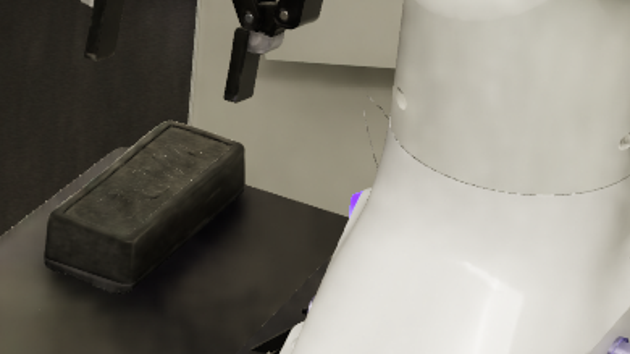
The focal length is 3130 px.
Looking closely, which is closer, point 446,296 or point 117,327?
point 446,296

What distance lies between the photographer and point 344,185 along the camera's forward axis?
6.887ft

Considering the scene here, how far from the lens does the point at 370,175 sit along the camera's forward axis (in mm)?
2096

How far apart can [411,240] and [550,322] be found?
0.221 ft

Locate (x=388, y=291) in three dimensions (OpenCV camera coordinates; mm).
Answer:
(30, 47, 1295)

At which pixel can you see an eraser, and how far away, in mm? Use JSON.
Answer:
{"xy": [142, 185], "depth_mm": 1586}

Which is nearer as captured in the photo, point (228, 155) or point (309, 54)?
point (228, 155)

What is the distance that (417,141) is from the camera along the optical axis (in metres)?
1.30

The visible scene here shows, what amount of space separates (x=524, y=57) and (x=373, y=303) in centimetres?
12.4

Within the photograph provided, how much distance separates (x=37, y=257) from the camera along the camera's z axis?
1571mm

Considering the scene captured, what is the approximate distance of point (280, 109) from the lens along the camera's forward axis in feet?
6.79

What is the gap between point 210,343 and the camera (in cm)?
151.5

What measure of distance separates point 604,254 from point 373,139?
779 millimetres

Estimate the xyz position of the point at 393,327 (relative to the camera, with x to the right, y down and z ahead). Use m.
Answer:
(0.032, 0.062, 1.286)

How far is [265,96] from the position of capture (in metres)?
2.07

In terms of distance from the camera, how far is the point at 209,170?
160.4 centimetres

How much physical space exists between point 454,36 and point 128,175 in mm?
369

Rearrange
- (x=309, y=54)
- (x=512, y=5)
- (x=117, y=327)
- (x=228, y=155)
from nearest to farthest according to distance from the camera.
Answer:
(x=512, y=5) < (x=117, y=327) < (x=228, y=155) < (x=309, y=54)
